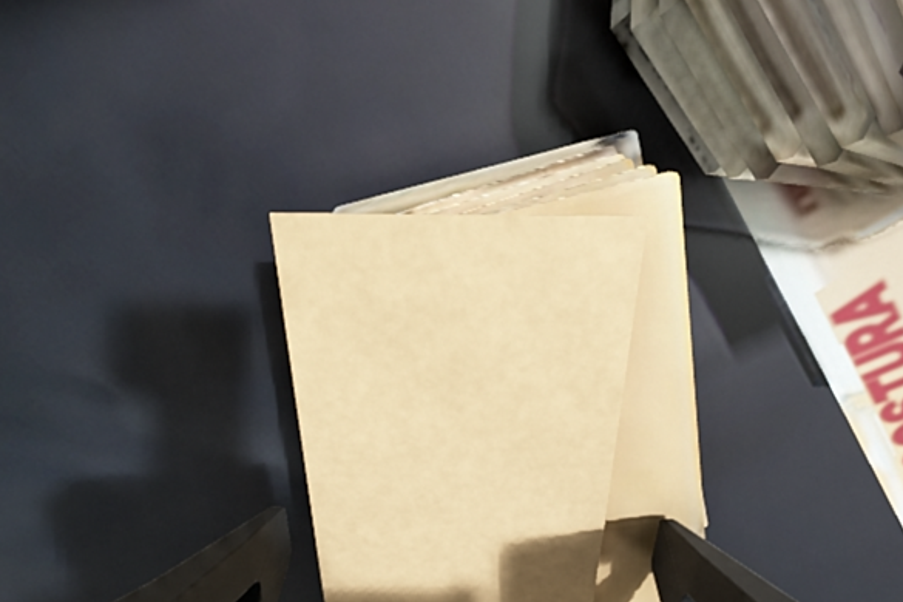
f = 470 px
Relative to the gripper's fingertips, the spot at <542, 59> is positioned 1 inch right, 4 inches up and 2 inches forward.
